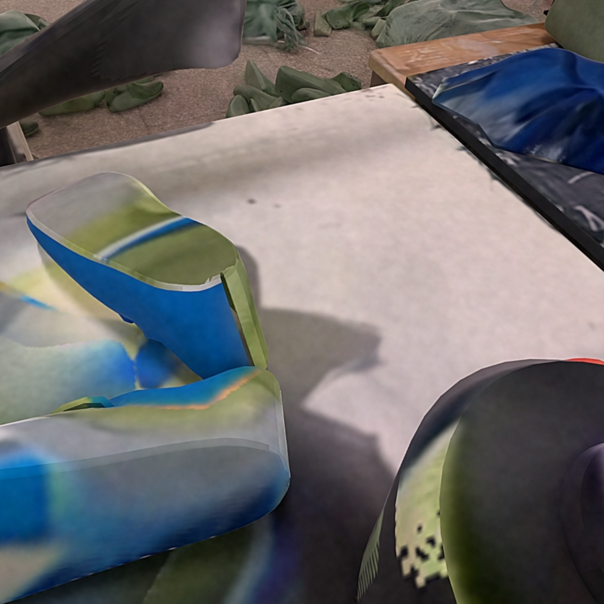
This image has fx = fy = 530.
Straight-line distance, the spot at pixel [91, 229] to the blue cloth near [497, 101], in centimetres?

41.6

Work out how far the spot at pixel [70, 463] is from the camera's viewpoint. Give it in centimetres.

22.3

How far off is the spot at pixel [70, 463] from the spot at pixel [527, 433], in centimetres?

18.1

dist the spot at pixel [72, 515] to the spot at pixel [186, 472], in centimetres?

5.2

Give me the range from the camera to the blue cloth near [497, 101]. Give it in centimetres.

52.9

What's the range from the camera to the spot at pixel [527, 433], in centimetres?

16.3

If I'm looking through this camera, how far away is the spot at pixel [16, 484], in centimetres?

21.9

